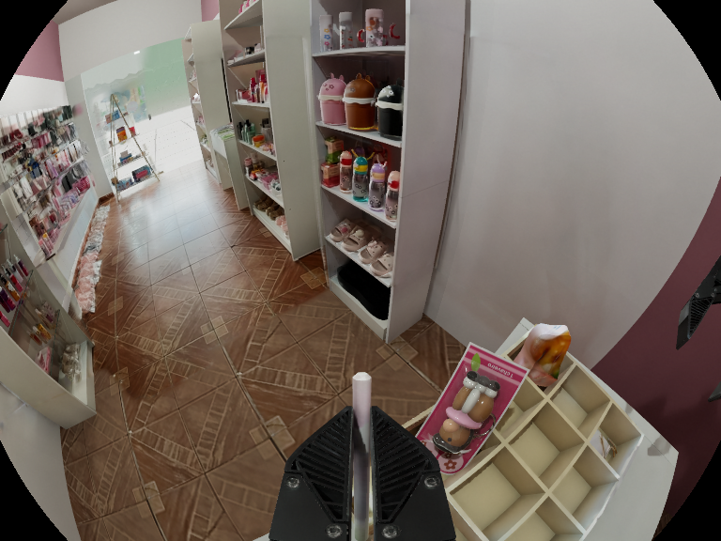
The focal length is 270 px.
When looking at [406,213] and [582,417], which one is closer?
[582,417]

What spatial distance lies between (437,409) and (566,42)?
981mm

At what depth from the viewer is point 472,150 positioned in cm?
91.8

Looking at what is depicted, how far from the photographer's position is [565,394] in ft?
0.840

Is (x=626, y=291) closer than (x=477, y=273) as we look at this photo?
Yes

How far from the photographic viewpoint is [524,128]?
712 mm

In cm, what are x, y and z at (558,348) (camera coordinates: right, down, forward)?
(20.0, 7.9, 22.0)

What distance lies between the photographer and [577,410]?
0.236 meters

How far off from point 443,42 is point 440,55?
49 mm

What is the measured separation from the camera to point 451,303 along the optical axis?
139.5cm

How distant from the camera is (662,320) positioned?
0.505m

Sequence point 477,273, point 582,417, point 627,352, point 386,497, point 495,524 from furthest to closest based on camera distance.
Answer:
point 477,273, point 627,352, point 582,417, point 495,524, point 386,497

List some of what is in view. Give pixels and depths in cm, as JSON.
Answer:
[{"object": "pink keychain card", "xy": [458, 412], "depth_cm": 19.2}, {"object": "pastel pen", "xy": [363, 425], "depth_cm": 11.9}, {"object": "orange packet", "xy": [535, 350], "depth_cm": 22.9}]

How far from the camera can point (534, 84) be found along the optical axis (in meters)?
0.600

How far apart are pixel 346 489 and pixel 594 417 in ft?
1.036

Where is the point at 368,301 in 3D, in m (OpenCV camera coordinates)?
(0.042, 0.167, 1.453)

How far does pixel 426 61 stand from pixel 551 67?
0.398 meters

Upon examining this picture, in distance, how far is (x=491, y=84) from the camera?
2.348 ft
